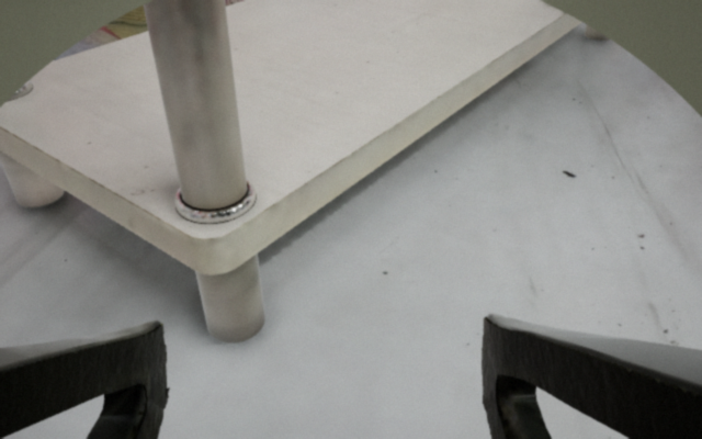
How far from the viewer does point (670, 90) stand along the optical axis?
446 millimetres

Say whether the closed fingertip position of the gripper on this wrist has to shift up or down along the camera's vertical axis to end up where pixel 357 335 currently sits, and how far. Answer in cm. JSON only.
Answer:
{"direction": "down", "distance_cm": 2.3}

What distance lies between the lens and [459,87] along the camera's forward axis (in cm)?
29.8

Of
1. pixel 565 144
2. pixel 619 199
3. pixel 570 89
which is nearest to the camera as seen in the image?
pixel 619 199

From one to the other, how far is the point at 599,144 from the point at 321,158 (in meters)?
0.227

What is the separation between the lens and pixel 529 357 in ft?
0.279

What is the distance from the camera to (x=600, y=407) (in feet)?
0.208

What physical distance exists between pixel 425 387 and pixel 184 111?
5.32 inches

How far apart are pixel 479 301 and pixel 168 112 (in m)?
0.158

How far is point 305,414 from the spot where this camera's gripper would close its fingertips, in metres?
0.112

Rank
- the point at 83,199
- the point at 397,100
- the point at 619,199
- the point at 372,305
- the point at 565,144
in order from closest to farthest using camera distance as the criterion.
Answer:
1. the point at 83,199
2. the point at 372,305
3. the point at 397,100
4. the point at 619,199
5. the point at 565,144

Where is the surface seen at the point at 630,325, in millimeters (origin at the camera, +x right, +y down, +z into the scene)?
(121, 46, 251)

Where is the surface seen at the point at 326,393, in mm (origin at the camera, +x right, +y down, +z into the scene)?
(-9, 67, 222)

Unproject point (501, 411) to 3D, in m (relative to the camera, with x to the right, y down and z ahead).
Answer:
(0.026, 0.033, 0.099)

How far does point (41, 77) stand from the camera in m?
0.305

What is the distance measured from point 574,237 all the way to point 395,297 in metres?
0.105

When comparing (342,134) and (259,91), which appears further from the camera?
(259,91)

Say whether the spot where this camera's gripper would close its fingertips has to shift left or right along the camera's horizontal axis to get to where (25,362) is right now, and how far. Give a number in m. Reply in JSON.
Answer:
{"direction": "left", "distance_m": 0.032}

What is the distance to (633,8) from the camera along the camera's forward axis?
0.053ft

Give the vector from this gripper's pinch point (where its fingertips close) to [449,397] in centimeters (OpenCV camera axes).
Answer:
(4.3, 4.2, 10.7)

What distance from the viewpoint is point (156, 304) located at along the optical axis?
0.260m

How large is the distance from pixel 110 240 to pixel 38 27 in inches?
11.97

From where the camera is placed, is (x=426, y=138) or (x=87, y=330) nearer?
(x=87, y=330)

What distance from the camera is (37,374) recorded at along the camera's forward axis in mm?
68

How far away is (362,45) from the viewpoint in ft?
1.121

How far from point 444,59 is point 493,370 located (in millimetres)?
250
